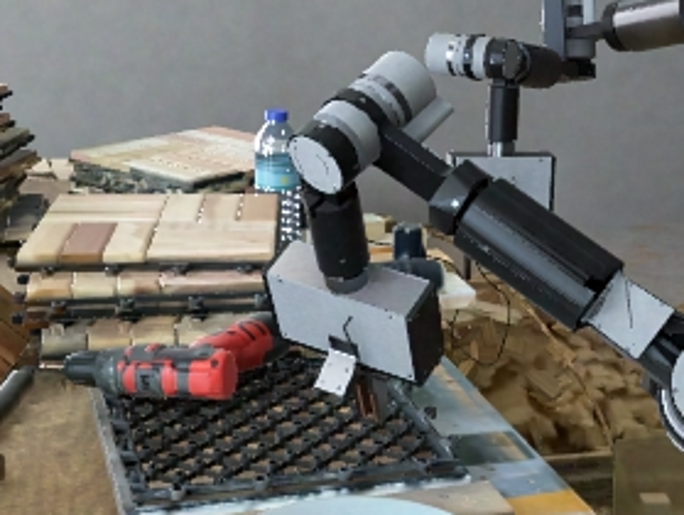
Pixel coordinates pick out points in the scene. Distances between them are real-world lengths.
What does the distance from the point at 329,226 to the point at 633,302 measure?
23.8 centimetres

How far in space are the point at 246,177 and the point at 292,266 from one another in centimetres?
86.0

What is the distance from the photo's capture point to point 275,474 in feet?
4.094

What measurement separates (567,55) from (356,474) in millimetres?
1081

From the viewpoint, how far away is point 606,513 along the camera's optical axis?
246.1 centimetres

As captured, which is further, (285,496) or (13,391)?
(13,391)

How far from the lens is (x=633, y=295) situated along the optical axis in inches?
39.35

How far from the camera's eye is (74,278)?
1.587 metres

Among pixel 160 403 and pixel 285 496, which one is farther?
pixel 160 403

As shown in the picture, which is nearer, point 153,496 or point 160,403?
point 153,496

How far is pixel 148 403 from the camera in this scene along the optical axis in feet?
4.657

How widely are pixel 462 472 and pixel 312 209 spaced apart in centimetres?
32.8

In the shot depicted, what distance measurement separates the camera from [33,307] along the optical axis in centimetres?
156.3

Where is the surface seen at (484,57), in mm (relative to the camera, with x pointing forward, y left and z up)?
(1885, -189, 264)

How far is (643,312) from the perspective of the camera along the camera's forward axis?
995mm

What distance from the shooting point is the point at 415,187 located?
107.0 cm

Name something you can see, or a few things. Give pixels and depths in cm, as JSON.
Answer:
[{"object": "wooden tile", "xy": [91, 231], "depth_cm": 168.5}]

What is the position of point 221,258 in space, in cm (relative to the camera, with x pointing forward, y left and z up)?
(159.8, 13.5, -0.2)
